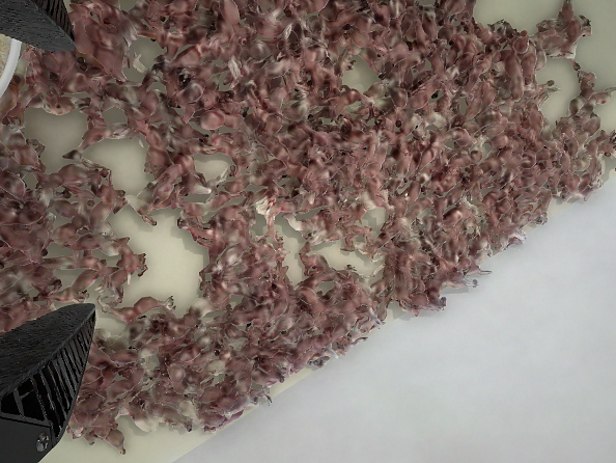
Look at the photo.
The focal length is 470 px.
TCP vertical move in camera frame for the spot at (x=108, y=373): Down.
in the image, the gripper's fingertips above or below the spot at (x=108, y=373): Above.
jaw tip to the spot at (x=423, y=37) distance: 10.8 inches.
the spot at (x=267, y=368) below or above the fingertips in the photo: Below.
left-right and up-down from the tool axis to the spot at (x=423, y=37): 6.8 inches right, then 4.2 inches up.
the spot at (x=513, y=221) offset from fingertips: 11.1 inches right, then 1.7 inches down, then 11.1 inches forward.
